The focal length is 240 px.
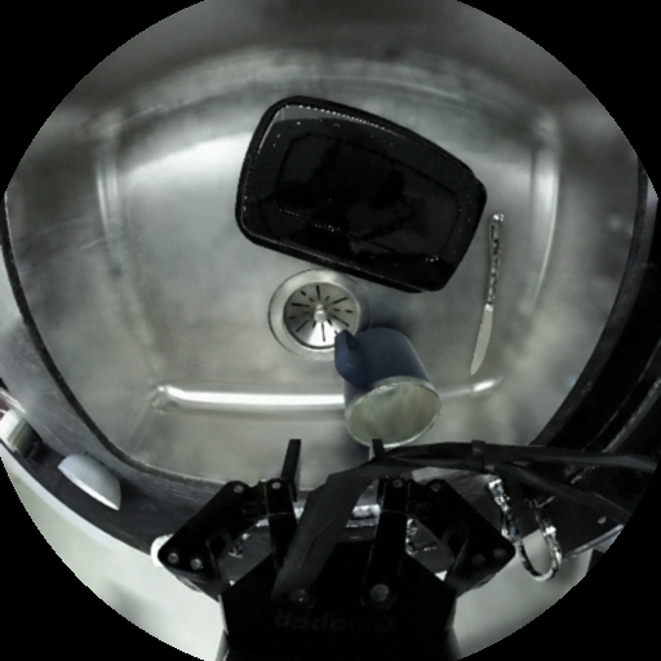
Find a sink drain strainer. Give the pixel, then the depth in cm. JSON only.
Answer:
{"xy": [310, 318], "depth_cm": 29.2}

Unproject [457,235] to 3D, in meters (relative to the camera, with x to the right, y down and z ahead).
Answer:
(0.102, -0.076, 0.167)

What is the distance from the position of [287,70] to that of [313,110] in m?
0.084

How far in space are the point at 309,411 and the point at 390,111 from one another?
35.2cm

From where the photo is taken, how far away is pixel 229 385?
309 mm

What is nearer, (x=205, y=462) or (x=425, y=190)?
(x=425, y=190)

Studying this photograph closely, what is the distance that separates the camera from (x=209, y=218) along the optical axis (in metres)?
0.202

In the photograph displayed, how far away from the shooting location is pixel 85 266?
16.1cm

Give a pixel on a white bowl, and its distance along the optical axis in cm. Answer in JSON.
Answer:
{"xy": [97, 478], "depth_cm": 17.8}

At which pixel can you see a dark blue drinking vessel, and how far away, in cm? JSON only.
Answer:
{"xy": [390, 395], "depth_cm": 28.5}

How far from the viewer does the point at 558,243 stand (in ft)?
0.594

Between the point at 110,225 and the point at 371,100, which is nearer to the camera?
the point at 371,100

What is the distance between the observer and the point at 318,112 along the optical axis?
0.387ft

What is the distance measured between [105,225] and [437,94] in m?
0.374

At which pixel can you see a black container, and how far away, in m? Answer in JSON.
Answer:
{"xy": [402, 220], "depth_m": 0.164}

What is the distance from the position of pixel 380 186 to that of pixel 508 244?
182 millimetres

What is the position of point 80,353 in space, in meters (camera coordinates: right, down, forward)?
(-0.269, 0.024, 0.162)

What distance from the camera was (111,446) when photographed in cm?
18.9

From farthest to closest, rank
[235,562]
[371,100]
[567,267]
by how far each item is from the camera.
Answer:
[235,562], [567,267], [371,100]

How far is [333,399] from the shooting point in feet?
1.036

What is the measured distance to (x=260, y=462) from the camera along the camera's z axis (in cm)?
24.3

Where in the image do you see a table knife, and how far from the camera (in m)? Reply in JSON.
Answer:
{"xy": [497, 227], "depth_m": 0.199}
